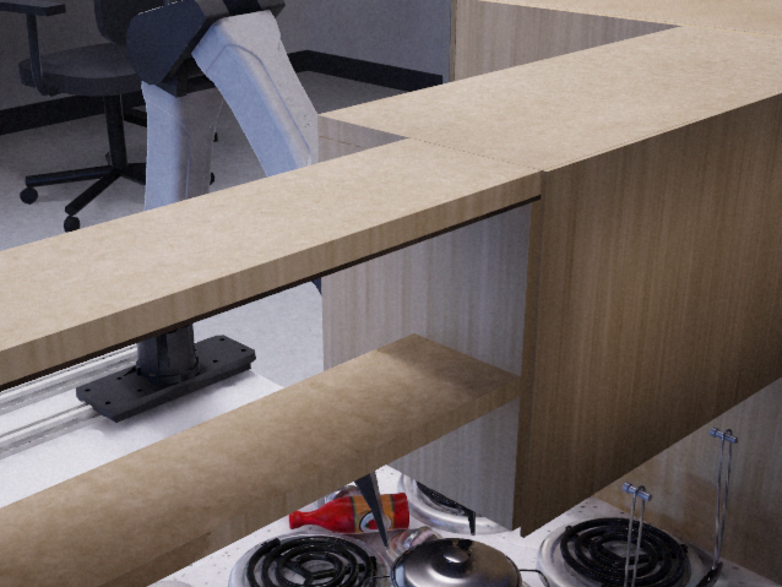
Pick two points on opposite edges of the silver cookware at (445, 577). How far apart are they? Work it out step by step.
True size: about 9.0 cm
Endpoints: (392, 577), (519, 577)
Size in pixels = 519 - 392 = 127 px
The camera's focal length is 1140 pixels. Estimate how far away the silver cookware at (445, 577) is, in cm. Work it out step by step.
Depth = focal length * true size / size in pixels = 1140 * 9.0 / 127 = 80.8 cm
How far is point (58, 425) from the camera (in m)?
1.179
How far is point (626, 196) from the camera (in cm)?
57.3
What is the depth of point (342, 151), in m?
0.624
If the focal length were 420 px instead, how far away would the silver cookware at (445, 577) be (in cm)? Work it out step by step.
Depth = focal length * true size / size in pixels = 420 * 9.0 / 127 = 29.8 cm
